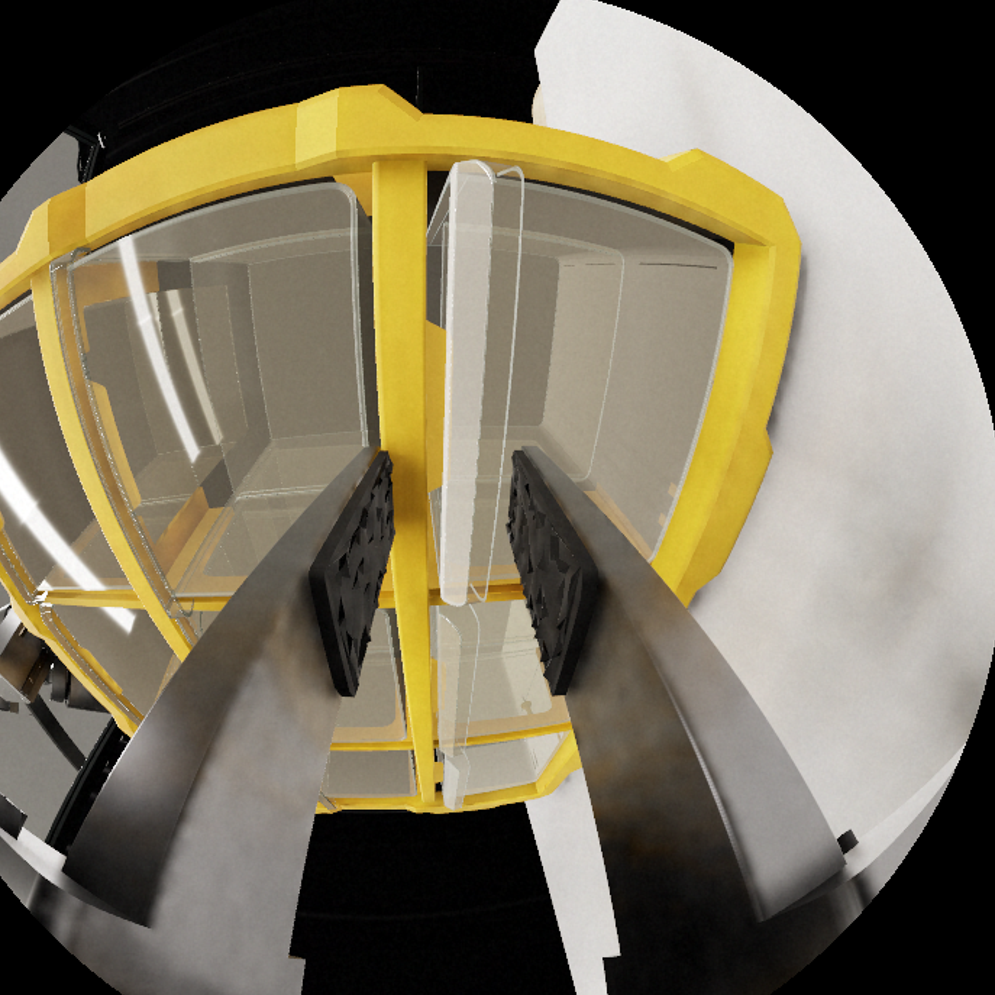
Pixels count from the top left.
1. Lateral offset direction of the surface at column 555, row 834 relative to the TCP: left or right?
right
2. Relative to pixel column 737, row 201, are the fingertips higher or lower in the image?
lower
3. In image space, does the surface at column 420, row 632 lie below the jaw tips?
yes
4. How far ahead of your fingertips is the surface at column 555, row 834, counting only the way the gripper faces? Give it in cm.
2.6
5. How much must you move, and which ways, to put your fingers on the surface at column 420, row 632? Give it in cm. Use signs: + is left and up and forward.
(1.0, -5.3, 1.1)
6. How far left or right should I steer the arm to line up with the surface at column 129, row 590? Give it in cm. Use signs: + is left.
12.6
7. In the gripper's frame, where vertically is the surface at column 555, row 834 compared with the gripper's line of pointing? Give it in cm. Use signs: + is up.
-33.6
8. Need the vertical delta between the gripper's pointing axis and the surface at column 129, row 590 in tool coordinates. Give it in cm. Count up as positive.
-3.9
